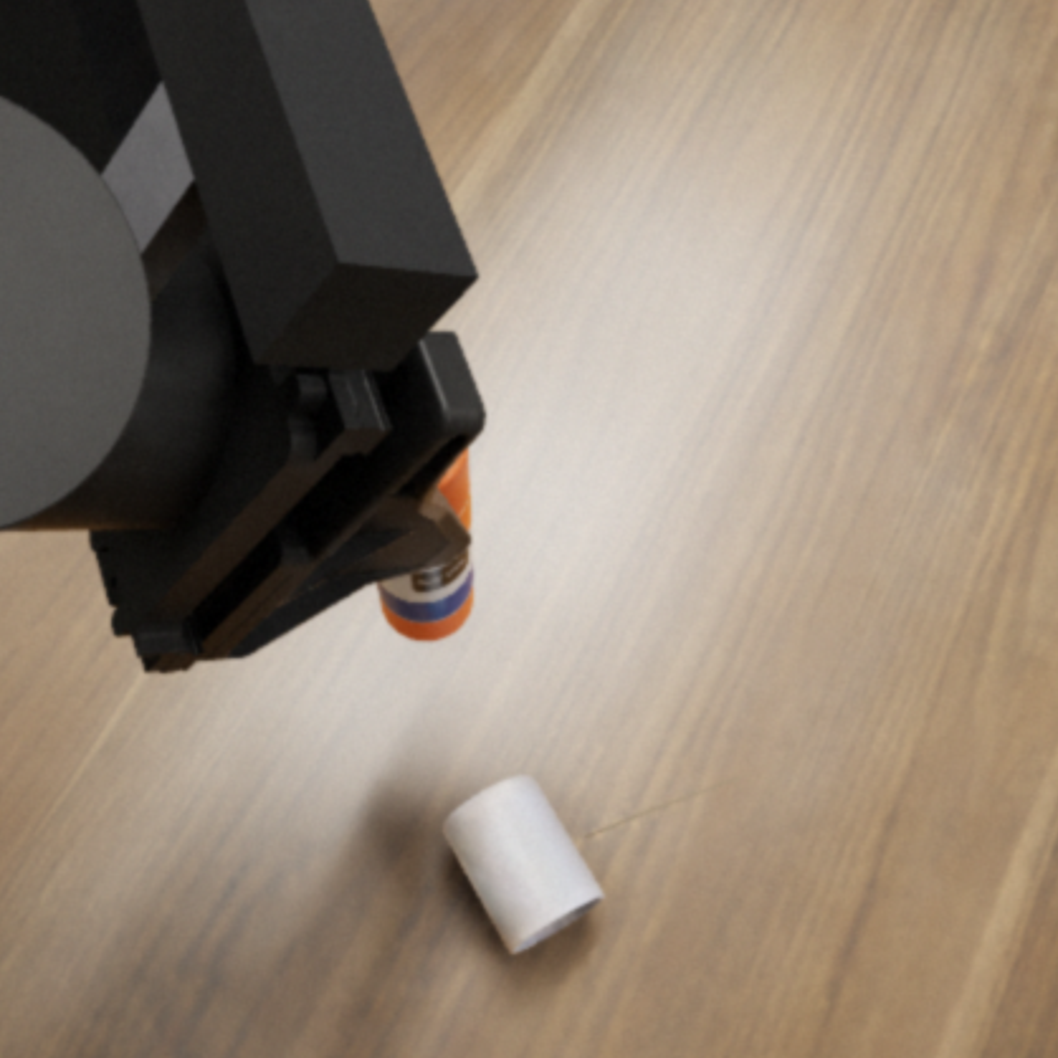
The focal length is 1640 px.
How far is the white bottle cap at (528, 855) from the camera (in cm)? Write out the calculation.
Actual size: about 3.3 cm
Edge pixels: (473, 888), (566, 834)
Size in the image = sqrt((566 - 473)^2 + (888 - 834)^2) = 108 px
Distance = focal length * actual size / size in the image = 1640 * 3.3 / 108 = 50.1 cm
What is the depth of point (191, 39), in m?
0.255
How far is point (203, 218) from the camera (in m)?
0.265
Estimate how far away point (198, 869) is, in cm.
52.3
